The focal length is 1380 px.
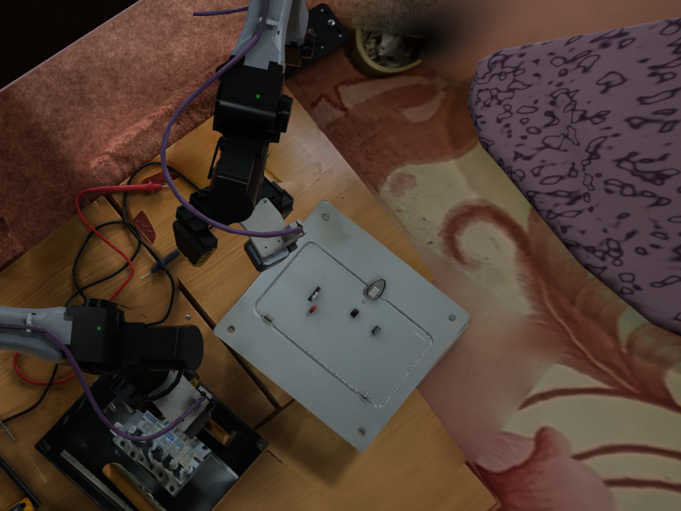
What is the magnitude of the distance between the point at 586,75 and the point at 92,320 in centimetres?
81.5

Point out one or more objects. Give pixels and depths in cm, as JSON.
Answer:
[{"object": "grey box cover", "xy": [318, 363], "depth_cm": 187.9}]

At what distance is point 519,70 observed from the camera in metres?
1.999

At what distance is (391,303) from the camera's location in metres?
1.903

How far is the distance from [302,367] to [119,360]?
292 mm

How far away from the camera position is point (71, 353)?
1.622m

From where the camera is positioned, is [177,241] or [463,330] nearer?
[177,241]

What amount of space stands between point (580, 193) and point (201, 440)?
0.637 m

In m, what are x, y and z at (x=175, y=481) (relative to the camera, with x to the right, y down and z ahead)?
(-0.223, 0.305, 1.860)

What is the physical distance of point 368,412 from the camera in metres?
1.869

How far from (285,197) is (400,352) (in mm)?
291

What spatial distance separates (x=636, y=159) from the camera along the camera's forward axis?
1.958m

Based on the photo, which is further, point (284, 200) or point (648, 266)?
point (648, 266)

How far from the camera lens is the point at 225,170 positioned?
61.60 inches

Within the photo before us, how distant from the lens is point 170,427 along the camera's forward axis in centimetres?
168.8

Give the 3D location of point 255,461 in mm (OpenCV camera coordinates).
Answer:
(-117, 283, 1896)

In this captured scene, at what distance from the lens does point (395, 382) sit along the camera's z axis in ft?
6.166

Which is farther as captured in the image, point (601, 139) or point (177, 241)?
point (601, 139)
